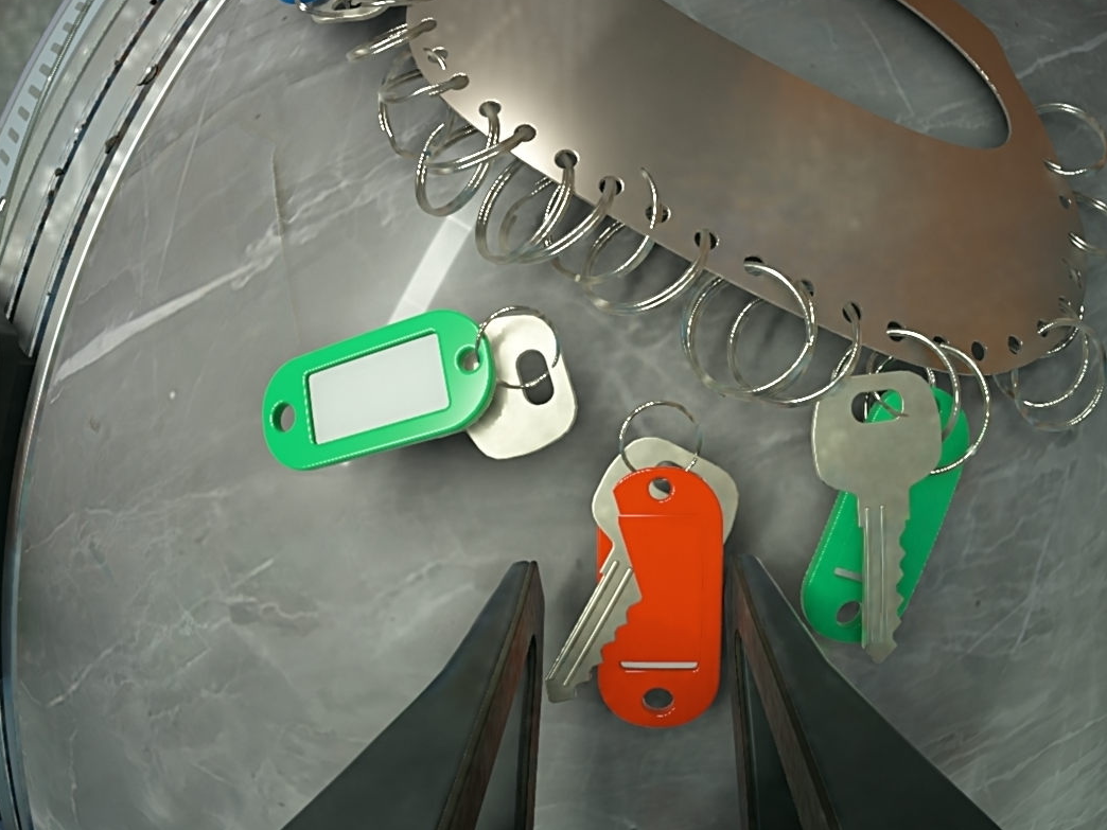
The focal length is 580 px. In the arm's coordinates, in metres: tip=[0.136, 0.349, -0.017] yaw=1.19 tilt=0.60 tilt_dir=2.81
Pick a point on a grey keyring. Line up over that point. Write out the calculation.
Grey keyring: pixel (669, 80)
Going straight down, the gripper lands at: (636, 558)
Error right in the image: about 0.010 m
Error up in the image: about 0.096 m
Image right, in the arm's axes = (cos(yaw), sin(yaw)) = (cos(1.19), sin(1.19)) = (0.372, 0.928)
Image up, in the arm's axes = (-sin(yaw), cos(yaw)) = (-0.928, 0.372)
Move = error right * image right + error up * image up = 0.010 * (0.372, 0.928) + 0.096 * (-0.928, 0.372) = (-0.085, 0.045) m
Target = tip + move = (0.136, 0.349) + (-0.085, 0.045) = (0.051, 0.394) m
Length of the move = sqrt((-0.085)^2 + 0.045^2) = 0.096 m
Lined up before moving (within 0.02 m)? 0.096 >= 0.02, so no
